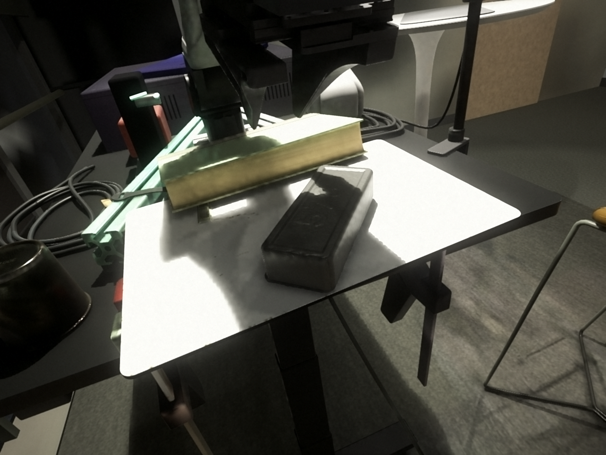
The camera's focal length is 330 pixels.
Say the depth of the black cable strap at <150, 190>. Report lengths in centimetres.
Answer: approximately 38.7 cm
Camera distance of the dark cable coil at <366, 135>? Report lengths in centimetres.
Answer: approximately 57.6 cm
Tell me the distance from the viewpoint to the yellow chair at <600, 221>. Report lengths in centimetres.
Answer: approximately 65.6 cm
